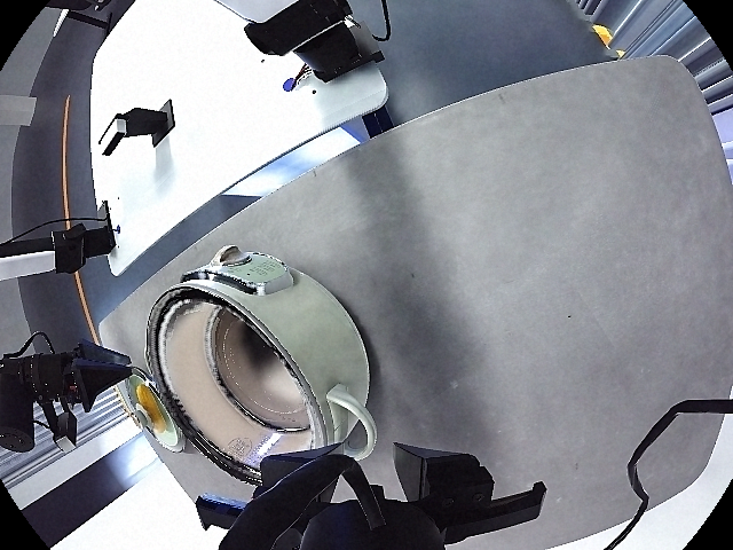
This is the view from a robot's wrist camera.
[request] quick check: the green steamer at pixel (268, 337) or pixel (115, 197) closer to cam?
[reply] The green steamer at pixel (268, 337)
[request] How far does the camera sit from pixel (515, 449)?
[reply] 29.3 cm
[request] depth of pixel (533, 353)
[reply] 27.0 cm
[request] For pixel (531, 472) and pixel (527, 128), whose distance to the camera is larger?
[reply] Pixel (531, 472)
